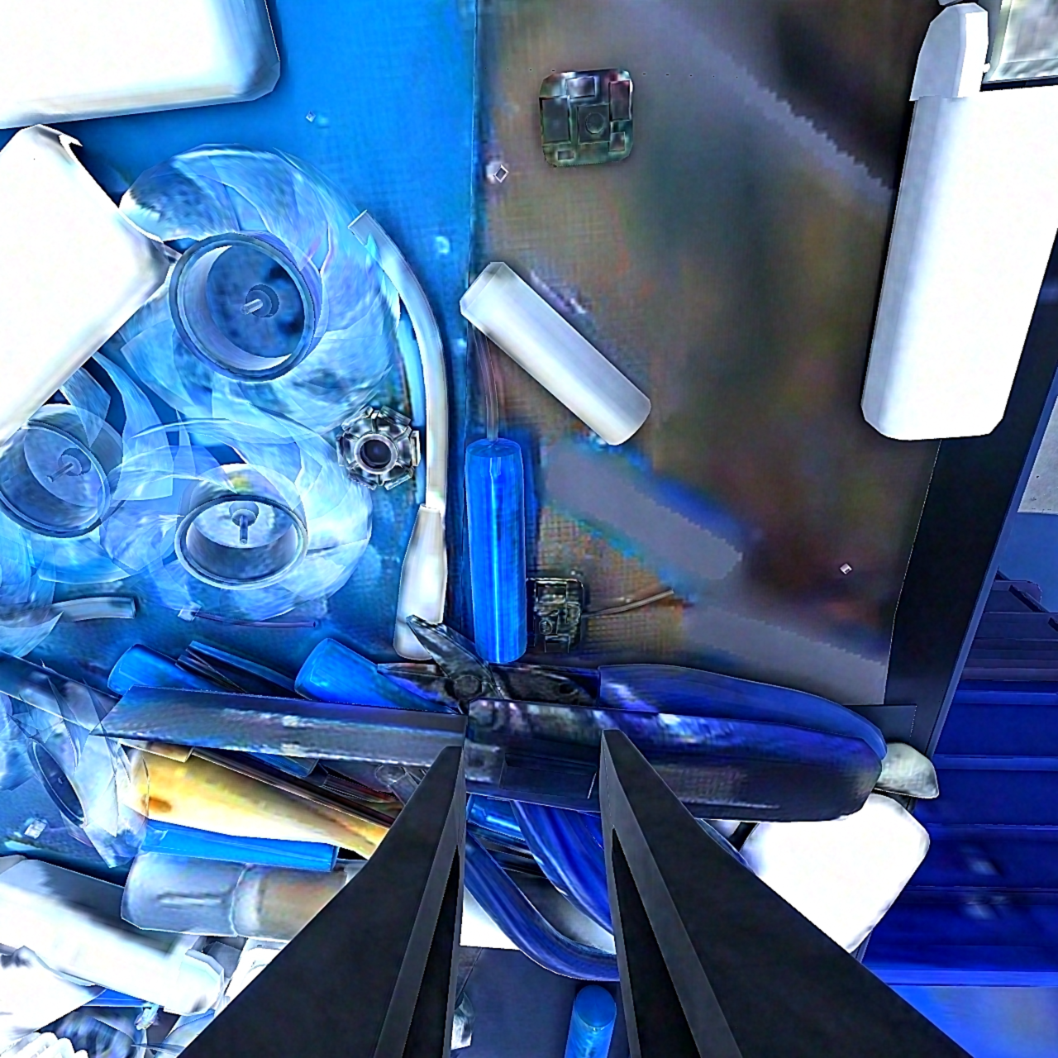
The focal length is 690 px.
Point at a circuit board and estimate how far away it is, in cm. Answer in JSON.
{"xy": [545, 604], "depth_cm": 16.6}
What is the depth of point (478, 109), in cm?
12.1
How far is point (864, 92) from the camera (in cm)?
12.0
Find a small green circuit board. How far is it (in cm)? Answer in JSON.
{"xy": [598, 103], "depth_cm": 12.0}
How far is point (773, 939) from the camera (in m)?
0.061
